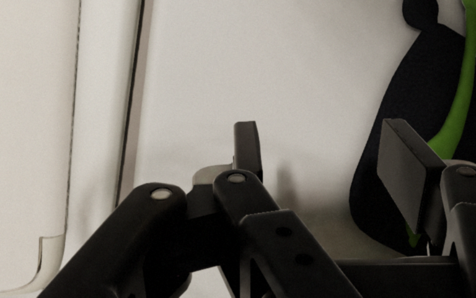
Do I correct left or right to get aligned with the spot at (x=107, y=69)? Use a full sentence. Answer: The lateral correction needed for the spot at (x=107, y=69) is to the left.
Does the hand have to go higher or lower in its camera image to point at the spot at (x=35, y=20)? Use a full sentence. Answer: In this camera frame, the fingers aim at the spot at (x=35, y=20) once they move up.
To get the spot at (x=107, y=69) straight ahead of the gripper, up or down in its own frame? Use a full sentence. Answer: To aim directly at the spot at (x=107, y=69), the end effector must shift, in its own frame, down.
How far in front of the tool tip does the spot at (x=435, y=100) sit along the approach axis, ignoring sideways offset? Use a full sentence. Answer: The gripper's remaining advance to be level with the spot at (x=435, y=100) is 11.7cm.
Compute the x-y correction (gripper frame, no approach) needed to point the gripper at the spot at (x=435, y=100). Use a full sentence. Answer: To line the gripper up with the spot at (x=435, y=100) in its own frame, it should move 9.3cm to the right and 3.0cm down.
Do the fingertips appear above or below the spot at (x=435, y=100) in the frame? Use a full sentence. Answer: In the frame, the fingertips are below the spot at (x=435, y=100).
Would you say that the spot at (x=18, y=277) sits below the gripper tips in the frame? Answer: Yes.
